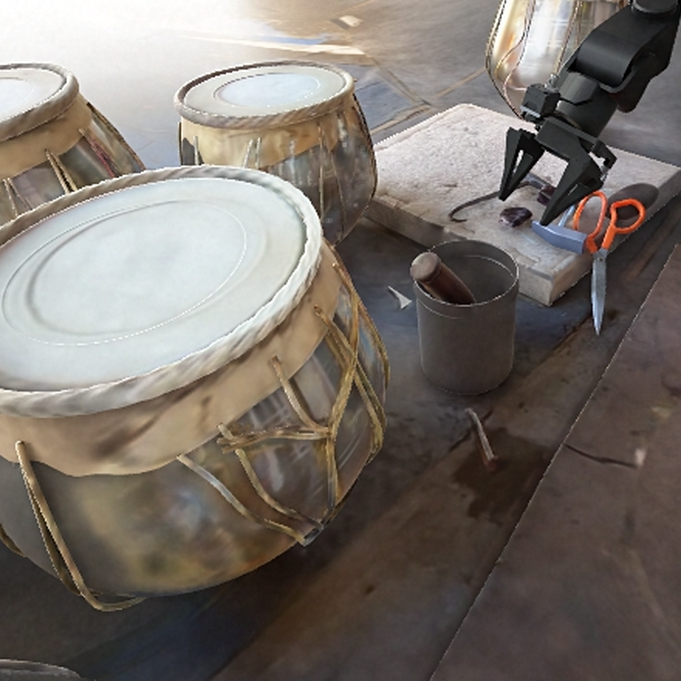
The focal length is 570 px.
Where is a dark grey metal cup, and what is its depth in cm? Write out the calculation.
Pixel: (452, 339)
Endpoints: (466, 240), (466, 394)
Apparent size = 394 − 240 = 154 px
True size ≈ 19.1 cm
Depth = focal length × true size / apparent size = 570 × 19.1 / 154 = 70.7 cm
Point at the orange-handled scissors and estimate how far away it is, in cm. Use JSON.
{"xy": [599, 254], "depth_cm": 82.4}
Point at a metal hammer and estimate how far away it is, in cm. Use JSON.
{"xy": [562, 236], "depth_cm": 82.1}
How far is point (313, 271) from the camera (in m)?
0.407
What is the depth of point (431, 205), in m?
0.952
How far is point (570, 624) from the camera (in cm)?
48.1
